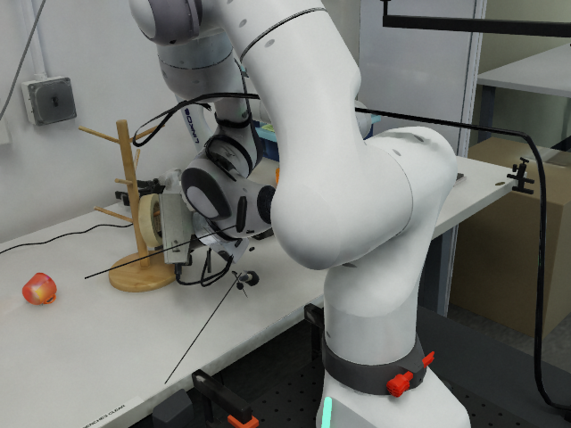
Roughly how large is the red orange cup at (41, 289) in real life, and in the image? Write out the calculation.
Real size ≈ 6.5 cm
Edge pixels: (30, 303), (52, 279)
Apparent size = √((52 − 30)² + (303 − 279)²) = 33 px
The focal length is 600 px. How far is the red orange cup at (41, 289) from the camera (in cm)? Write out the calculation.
Distance = focal length × real size / apparent size = 600 × 6.5 / 33 = 118.2 cm
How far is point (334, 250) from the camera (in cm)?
56.9
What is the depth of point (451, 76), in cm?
199.6
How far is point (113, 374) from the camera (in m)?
1.034
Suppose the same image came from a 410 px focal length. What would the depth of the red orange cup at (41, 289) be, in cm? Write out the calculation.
Distance = focal length × real size / apparent size = 410 × 6.5 / 33 = 80.8 cm
